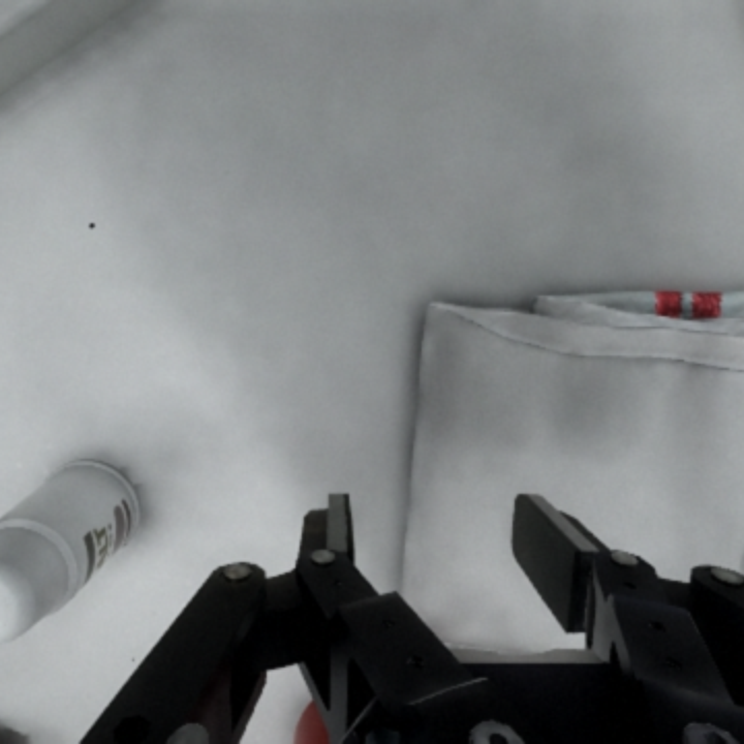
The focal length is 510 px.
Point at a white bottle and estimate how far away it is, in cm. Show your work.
Pixel: (34, 540)
Edges: (2, 514), (78, 592)
Apparent size = √((78 - 2)² + (592 - 514)²) = 109 px
True size ≈ 3.7 cm
Depth = focal length · true size / apparent size = 510 · 3.7 / 109 = 17.3 cm
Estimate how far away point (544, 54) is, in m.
0.190
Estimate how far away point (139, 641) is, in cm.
23.0
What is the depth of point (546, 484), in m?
0.207
